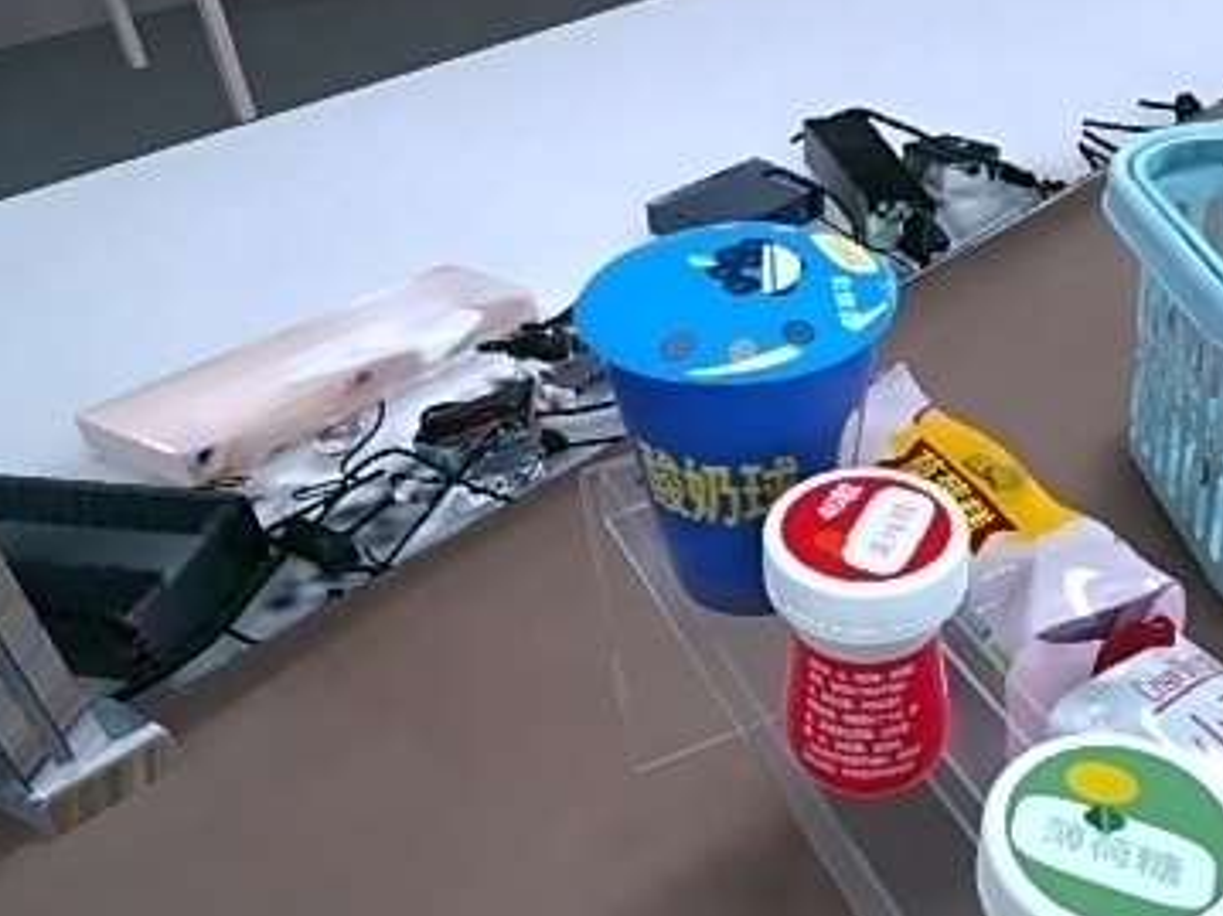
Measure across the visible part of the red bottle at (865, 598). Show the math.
Actual size ~ 9.5 cm
Endpoints: (865, 470), (865, 796)
Size in pixels = 796 - 470 = 326 px
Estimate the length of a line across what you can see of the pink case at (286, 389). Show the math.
Actual size ~ 30.5 cm
Endpoints: (115, 459), (530, 290)
Size in pixels = sqrt((530 - 115)**2 + (459 - 290)**2) = 448 px
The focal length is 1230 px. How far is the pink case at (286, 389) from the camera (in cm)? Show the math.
Distance = focal length * actual size / size in pixels = 1230 * 30.5 / 448 = 83.7 cm
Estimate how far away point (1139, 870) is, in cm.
24.1
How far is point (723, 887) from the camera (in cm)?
52.6
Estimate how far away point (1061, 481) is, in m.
0.735
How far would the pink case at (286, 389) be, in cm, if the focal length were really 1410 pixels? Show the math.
Distance = focal length * actual size / size in pixels = 1410 * 30.5 / 448 = 96.0 cm
